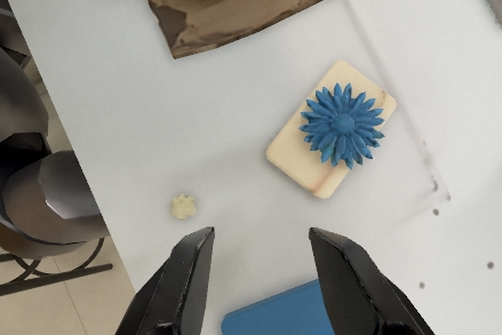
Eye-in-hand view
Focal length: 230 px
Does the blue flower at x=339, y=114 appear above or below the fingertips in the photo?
Above
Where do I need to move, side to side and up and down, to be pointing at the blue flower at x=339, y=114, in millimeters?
55 to the right; 40 up
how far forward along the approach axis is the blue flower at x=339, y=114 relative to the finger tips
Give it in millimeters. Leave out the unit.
72
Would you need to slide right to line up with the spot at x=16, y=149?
No
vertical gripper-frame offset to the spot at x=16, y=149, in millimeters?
3 up
